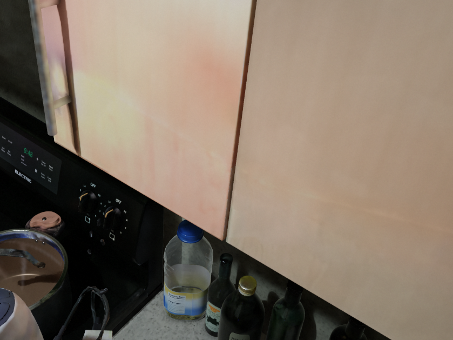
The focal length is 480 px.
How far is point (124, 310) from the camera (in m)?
1.076
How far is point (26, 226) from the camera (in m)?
1.062
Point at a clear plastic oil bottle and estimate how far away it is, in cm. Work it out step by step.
Pixel: (180, 257)
Endpoints: (164, 277), (210, 279)
Apparent size = sqrt((210 - 164)**2 + (279 - 277)**2) = 46 px
True size ~ 10.4 cm
Distance = focal length * true size / apparent size = 480 * 10.4 / 46 = 108.5 cm
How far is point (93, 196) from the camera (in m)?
1.035
